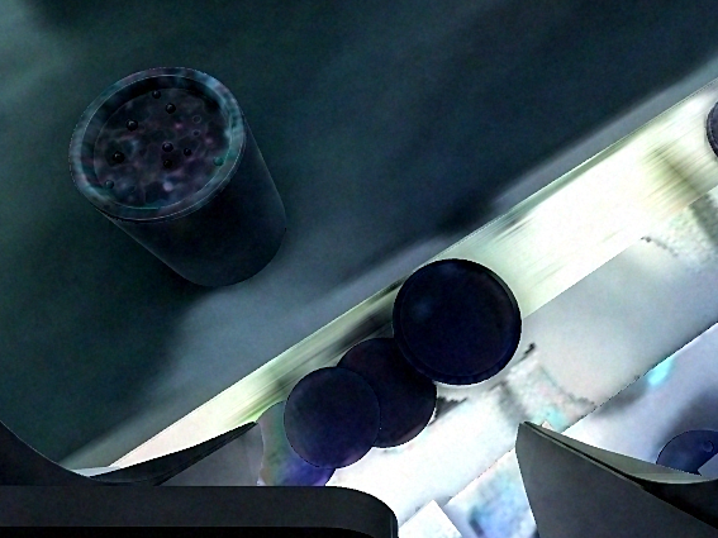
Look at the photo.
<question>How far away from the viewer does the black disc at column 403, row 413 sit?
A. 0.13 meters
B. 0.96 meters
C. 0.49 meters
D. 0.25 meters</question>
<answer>D.</answer>
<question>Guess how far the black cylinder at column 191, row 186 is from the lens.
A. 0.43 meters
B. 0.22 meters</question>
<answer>B.</answer>
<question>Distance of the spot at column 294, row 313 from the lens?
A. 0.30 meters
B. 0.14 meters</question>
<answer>A.</answer>
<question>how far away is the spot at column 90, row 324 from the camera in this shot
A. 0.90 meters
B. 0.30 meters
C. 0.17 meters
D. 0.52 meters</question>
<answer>B.</answer>
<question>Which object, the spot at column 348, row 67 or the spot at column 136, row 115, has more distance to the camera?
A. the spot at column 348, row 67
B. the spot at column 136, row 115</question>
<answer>A.</answer>
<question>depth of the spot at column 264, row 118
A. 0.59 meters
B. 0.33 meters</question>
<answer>B.</answer>
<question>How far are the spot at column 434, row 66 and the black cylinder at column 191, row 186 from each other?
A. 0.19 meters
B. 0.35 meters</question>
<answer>A.</answer>
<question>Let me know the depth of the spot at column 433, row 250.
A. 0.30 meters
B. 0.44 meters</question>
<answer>A.</answer>
